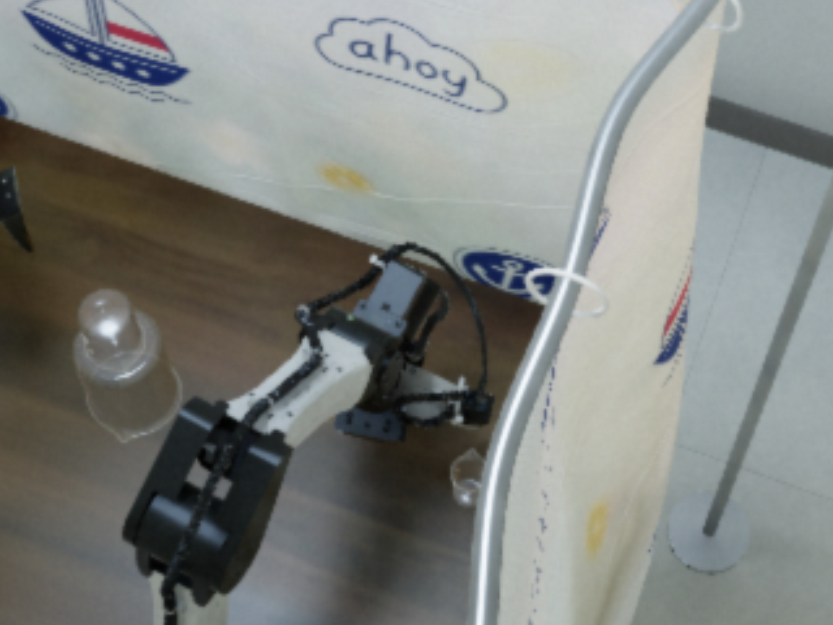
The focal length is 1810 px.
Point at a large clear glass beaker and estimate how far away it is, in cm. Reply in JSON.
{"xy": [147, 407], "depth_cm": 182.1}
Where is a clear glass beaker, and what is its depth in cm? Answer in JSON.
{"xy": [100, 329], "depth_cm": 170.8}
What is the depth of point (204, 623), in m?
1.48
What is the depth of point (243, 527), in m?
1.39
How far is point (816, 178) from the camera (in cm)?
293.9
